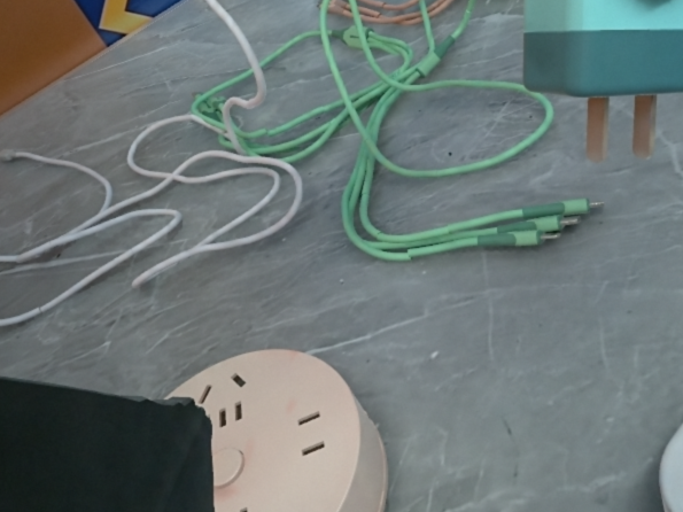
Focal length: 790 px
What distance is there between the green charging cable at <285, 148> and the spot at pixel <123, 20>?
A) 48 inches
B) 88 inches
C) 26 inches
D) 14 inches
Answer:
D) 14 inches
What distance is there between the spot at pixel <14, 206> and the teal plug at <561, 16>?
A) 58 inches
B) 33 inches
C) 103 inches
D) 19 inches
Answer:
D) 19 inches
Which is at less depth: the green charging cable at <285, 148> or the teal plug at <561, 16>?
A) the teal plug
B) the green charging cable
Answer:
A) the teal plug
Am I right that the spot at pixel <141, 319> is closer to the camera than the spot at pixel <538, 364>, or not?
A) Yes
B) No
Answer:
B) No
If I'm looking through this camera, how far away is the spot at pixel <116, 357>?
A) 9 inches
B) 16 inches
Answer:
B) 16 inches
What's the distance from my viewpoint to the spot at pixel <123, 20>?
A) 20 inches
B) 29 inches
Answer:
B) 29 inches
